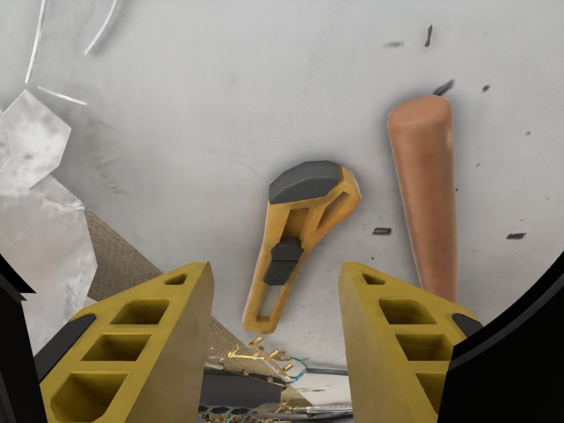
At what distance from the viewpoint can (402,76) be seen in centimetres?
11.3

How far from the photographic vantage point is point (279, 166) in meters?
0.141

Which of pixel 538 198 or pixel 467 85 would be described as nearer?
pixel 467 85

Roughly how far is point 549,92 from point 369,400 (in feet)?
0.401

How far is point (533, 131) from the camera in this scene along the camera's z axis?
13.1 cm

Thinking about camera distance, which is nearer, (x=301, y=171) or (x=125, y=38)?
(x=125, y=38)

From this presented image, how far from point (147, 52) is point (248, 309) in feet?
0.520

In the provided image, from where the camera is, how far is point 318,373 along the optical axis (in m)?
0.322

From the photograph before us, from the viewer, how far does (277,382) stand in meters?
0.416

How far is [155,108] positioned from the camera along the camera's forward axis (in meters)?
0.119

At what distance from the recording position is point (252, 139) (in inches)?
5.13

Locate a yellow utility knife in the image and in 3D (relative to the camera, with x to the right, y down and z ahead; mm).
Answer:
(308,205), at (11, -2, 142)

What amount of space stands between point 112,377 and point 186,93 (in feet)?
0.294

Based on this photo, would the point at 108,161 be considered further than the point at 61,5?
Yes

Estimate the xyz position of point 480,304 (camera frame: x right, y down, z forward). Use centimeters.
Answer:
(14.5, 6.8, 24.2)

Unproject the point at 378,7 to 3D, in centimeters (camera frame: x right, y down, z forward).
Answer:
(2.8, -6.0, 9.7)

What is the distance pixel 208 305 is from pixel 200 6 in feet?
0.295

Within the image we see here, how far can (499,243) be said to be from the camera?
7.35 inches

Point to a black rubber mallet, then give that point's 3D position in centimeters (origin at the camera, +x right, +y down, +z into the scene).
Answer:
[420, 141], at (4.7, -2.4, 11.2)
